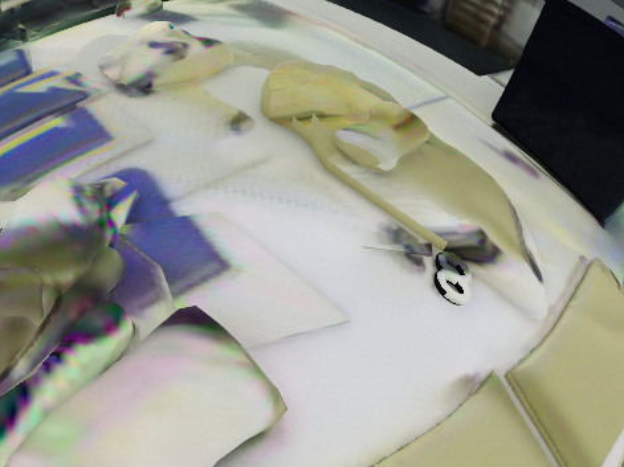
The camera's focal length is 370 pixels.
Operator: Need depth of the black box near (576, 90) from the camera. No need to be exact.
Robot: 57 cm
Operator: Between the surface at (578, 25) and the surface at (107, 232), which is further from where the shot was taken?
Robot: The surface at (578, 25)
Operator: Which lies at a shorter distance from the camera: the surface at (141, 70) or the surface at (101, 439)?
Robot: The surface at (101, 439)
